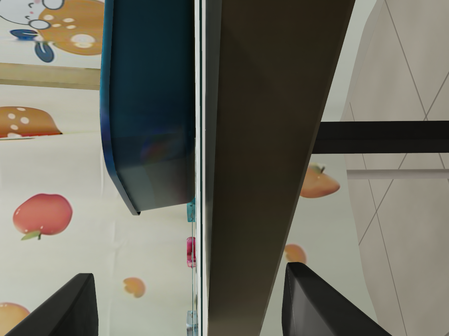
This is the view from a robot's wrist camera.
The gap from the gripper tips to the surface at [212, 64] is around 4.5 cm.
The gap from the gripper tips to the surface at [184, 156] is around 27.9 cm.
The gap from the gripper tips to the surface at [213, 299] is around 5.7 cm.
